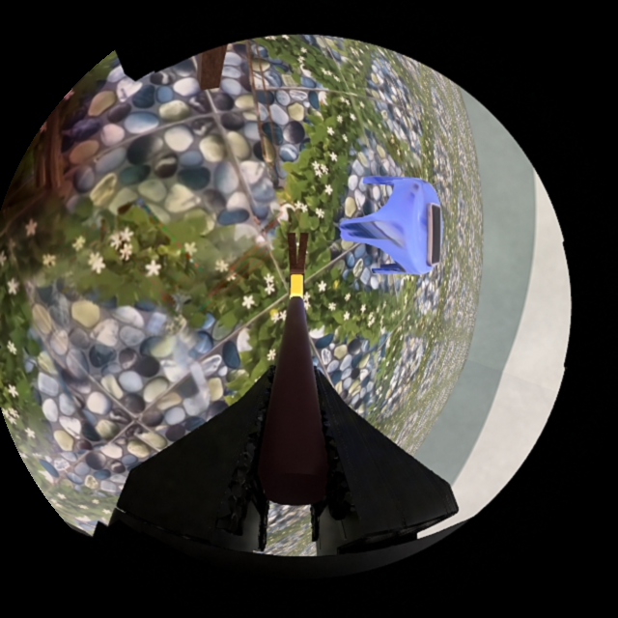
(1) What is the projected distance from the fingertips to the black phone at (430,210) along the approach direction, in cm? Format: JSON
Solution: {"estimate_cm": 35.1}
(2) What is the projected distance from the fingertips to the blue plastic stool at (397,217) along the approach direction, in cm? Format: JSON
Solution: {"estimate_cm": 32.6}
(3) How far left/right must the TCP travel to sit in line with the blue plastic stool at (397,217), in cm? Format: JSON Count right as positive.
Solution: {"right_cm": 17.6}
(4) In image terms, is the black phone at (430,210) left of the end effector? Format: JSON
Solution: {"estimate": false}
